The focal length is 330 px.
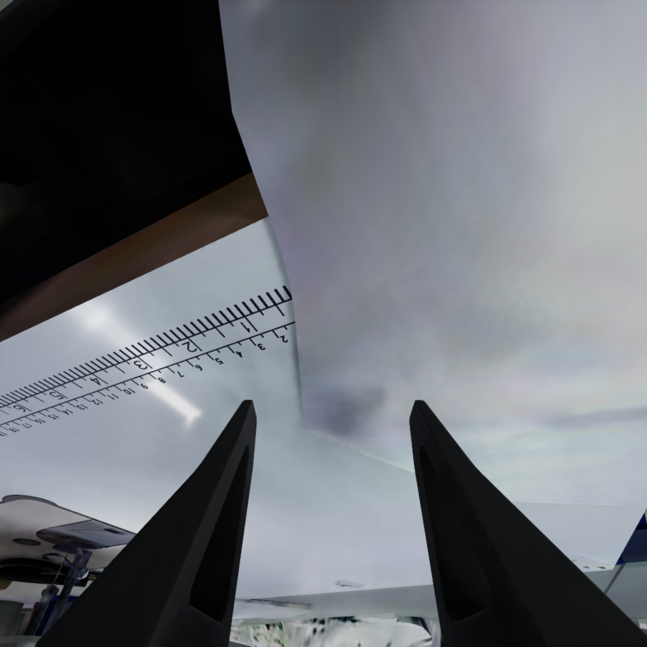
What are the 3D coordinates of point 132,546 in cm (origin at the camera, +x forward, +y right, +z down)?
(7.0, -4.1, 4.7)

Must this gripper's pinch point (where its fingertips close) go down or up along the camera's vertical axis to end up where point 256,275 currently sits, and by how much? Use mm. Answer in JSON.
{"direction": "up", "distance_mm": 48}

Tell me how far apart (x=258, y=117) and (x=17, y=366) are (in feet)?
0.467

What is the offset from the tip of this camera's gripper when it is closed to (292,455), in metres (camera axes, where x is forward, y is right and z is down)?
(0.063, -0.021, 0.043)

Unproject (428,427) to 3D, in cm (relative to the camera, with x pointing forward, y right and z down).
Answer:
(10.7, 3.4, 3.3)

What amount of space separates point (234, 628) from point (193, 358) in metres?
1.026

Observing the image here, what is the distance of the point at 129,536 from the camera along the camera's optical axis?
0.967ft

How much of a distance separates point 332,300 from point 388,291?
1.8cm

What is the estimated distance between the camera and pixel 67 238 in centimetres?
93.6

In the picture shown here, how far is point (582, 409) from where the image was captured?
0.147 m

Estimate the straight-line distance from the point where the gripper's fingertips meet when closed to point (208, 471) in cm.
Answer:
5.1

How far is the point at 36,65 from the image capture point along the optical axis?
672 mm

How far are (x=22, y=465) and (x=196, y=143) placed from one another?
0.769 m

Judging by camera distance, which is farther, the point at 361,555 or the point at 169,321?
the point at 361,555

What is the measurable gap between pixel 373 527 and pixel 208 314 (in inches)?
9.95

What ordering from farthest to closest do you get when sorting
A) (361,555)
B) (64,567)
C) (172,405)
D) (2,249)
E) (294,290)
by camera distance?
(2,249) > (64,567) > (361,555) > (172,405) > (294,290)

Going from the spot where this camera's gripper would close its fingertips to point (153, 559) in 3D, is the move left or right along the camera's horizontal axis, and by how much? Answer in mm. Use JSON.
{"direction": "left", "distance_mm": 39}

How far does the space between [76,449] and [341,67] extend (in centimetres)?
22.0

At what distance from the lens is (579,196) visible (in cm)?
8.3

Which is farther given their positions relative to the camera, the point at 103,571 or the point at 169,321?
the point at 169,321

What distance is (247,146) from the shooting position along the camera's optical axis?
7.6 cm

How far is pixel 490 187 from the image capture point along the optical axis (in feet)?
0.269

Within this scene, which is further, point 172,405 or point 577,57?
point 172,405

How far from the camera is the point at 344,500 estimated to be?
0.236 m

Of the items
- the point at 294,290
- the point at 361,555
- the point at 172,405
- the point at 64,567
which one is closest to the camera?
the point at 294,290

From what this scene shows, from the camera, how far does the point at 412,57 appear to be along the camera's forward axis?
0.214 feet

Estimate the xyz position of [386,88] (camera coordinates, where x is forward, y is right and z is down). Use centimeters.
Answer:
(6.9, 1.3, -4.9)
